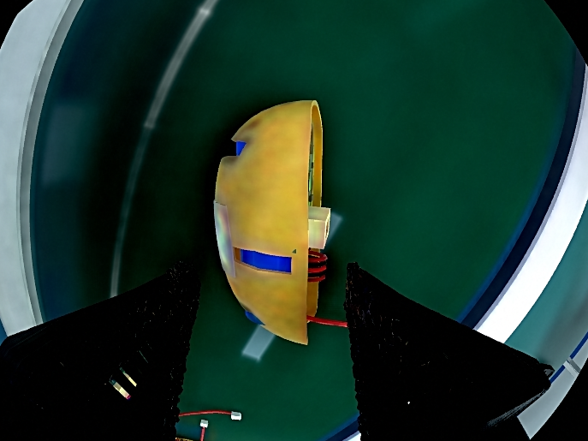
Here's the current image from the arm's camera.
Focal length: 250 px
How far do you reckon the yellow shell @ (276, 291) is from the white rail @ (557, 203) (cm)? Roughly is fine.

16

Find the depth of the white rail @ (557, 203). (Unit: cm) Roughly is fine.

9

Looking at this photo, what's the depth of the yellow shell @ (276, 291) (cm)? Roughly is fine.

8

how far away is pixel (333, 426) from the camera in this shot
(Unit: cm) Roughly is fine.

16

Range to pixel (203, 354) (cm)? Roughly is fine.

13

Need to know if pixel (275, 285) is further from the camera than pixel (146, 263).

no

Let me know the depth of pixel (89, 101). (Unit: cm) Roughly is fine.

8

